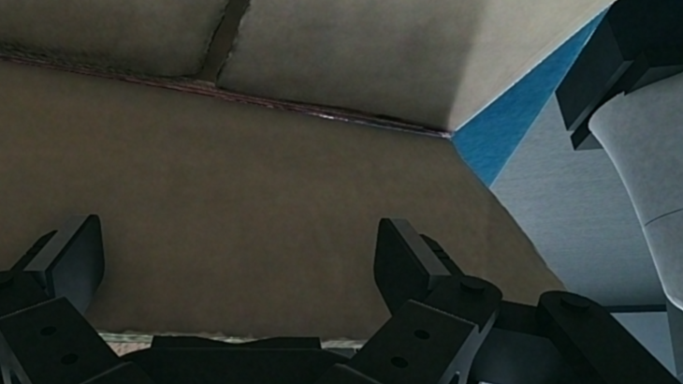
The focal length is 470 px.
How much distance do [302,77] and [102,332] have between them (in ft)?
0.56

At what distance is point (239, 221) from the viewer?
0.18 meters

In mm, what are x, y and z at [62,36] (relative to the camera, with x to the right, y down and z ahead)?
(-135, -75, 208)

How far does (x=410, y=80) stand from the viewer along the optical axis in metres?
0.27

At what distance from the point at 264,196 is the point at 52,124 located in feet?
0.31

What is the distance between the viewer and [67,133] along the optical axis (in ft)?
0.59

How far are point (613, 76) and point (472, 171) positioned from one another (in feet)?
1.29

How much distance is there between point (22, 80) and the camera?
7.82 inches

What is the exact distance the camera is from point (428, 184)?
262mm

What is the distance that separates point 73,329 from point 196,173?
0.13 metres

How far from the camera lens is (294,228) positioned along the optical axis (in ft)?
0.62

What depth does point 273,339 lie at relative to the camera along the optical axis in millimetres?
86

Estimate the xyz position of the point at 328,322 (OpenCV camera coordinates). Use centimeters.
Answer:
(-0.6, 4.4, 16.2)

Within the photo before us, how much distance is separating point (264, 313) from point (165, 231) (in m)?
0.05

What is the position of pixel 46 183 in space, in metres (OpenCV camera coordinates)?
(-0.109, -0.003, 0.156)

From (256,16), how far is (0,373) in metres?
0.17

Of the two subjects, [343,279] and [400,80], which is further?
[400,80]

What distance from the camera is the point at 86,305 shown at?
0.12m

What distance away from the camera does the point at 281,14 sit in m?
0.21
